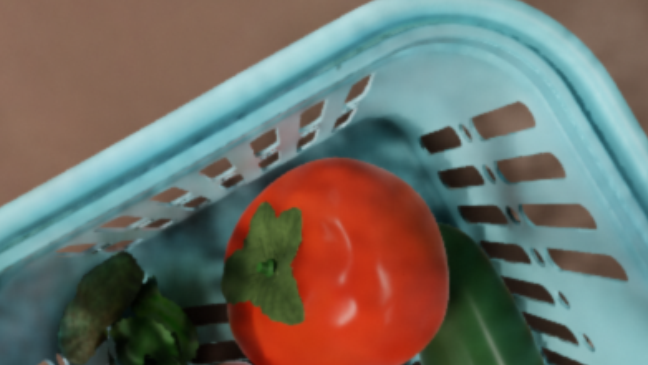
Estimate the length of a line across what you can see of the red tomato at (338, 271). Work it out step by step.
Real size ≈ 8.4 cm
Edges: (223, 271), (448, 271)
Size in pixels = 448 - 223 = 225 px
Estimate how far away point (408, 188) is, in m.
0.27
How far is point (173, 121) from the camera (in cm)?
18.2
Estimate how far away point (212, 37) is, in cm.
34.0
